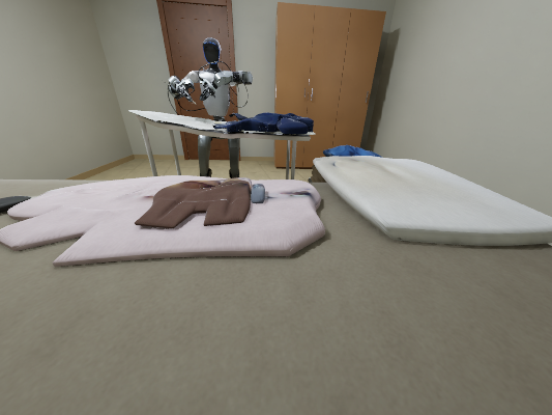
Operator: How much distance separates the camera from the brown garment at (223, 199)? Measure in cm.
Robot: Around 71.9 cm.
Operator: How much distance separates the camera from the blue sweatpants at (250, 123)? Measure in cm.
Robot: Around 110.2 cm.
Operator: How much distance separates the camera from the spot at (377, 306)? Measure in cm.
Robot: Around 40.6 cm.
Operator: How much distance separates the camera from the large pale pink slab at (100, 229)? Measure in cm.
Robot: Around 60.0 cm.
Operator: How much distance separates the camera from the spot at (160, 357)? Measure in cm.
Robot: Around 32.7 cm.
